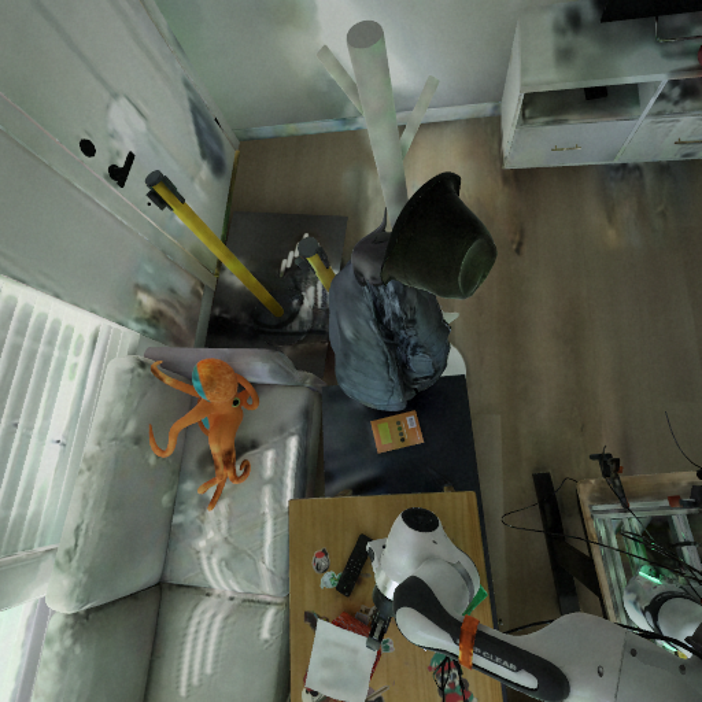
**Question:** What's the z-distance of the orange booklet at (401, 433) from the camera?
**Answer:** 160 centimetres

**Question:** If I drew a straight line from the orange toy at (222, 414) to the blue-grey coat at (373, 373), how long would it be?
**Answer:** 85 centimetres

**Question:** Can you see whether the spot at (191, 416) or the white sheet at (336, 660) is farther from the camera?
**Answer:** the spot at (191, 416)

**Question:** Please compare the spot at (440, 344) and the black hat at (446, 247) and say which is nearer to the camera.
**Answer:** the black hat at (446, 247)

